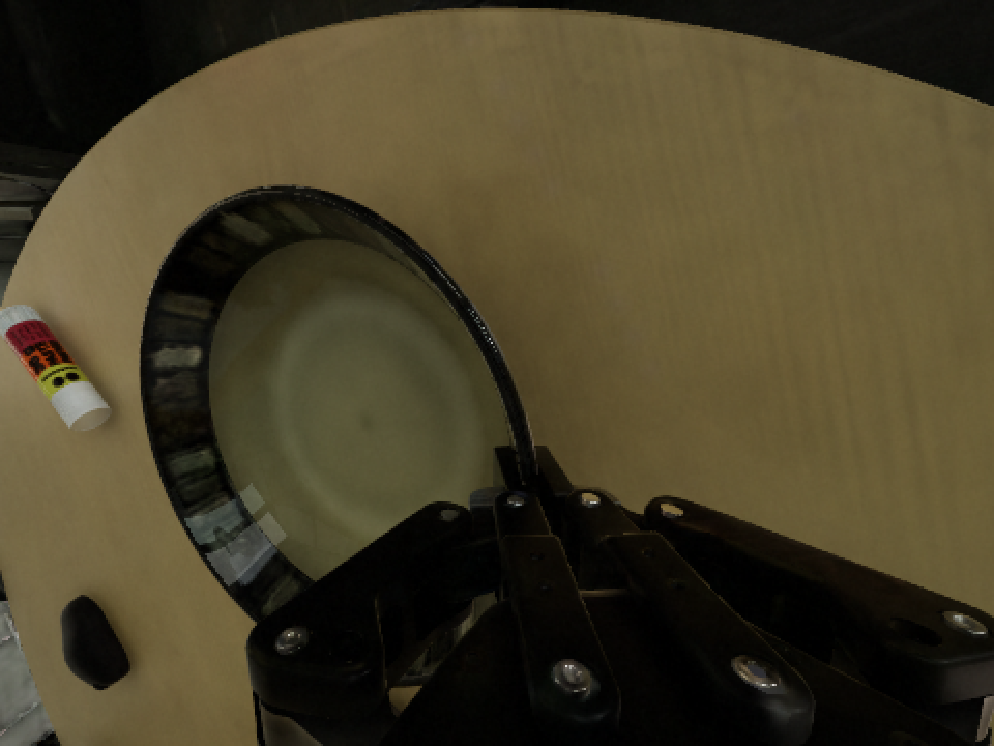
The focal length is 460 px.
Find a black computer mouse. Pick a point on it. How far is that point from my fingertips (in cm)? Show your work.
Where the fingertips would meet: at (519, 473), depth: about 16.7 cm
Black computer mouse: at (85, 643), depth: about 44.7 cm
Ahead = object depth - fingertip depth = 44.7 - 16.7 = 28.0 cm
Right of the fingertips: about -36.4 cm
Down from the fingertips: about 22.5 cm
Total distance = sqrt(ahead^2 + right^2 + down^2) = sqrt(28.0^2 + (-36.4)^2 + 22.5^2) = 51.1 cm
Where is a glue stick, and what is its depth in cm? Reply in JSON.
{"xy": [36, 342], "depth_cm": 36.6}
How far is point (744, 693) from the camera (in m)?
0.06
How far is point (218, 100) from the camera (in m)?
0.26
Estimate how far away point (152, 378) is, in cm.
22.4
